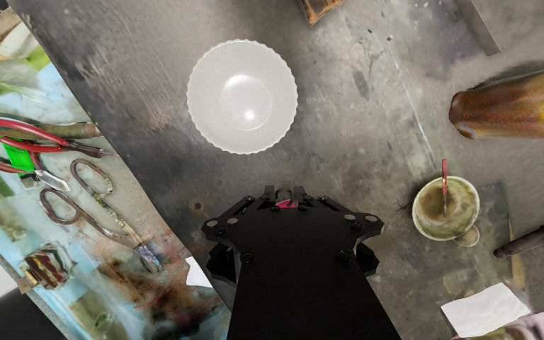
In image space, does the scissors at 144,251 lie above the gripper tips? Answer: No.
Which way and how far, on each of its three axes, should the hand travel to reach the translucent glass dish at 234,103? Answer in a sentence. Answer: The displacement from the fingertips to the translucent glass dish at 234,103 in the end-effector frame is 47 mm left, 76 mm up and 44 mm forward.
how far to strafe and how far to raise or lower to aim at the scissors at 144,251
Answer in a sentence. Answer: To center the scissors at 144,251 on the tool axis, the gripper moves 210 mm left and 139 mm down.
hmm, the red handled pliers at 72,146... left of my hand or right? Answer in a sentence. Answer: Relative to the gripper, the red handled pliers at 72,146 are on the left.
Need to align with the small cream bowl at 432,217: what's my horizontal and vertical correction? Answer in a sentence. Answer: Pointing the fingers straight at the small cream bowl at 432,217 calls for a shift of 167 mm right and 44 mm down.
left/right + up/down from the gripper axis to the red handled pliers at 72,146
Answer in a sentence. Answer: The in-plane displacement from the gripper axis to the red handled pliers at 72,146 amounts to 279 mm left and 25 mm up.
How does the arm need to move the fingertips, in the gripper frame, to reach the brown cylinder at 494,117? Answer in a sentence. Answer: To touch the brown cylinder at 494,117, the robot must shift its gripper 183 mm right, 63 mm up and 19 mm forward.
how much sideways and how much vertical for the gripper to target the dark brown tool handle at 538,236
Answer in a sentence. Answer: Pointing the fingers straight at the dark brown tool handle at 538,236 calls for a shift of 294 mm right and 68 mm down.
